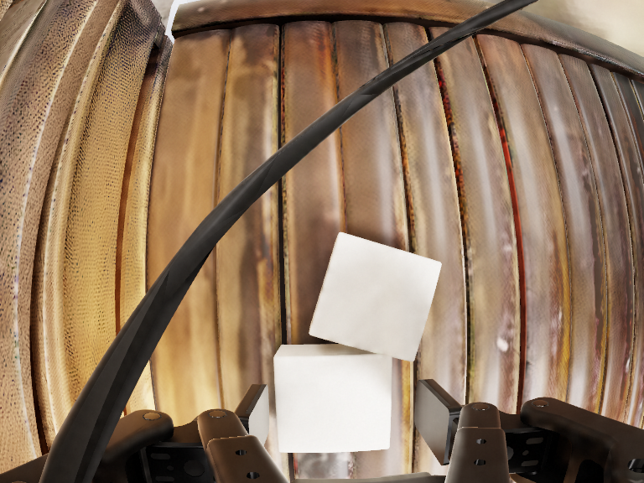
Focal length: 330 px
Would the white block at pixel (334, 391) be more than 8 centimeters from the camera in this shot? Reply YES or NO.
YES
Would pixel (357, 130) be more than 10 centimeters from the camera in this shot? Reply YES or NO.
YES
Would pixel (532, 7) be more than 10 centimeters from the camera in this shot? Reply YES or NO.
YES
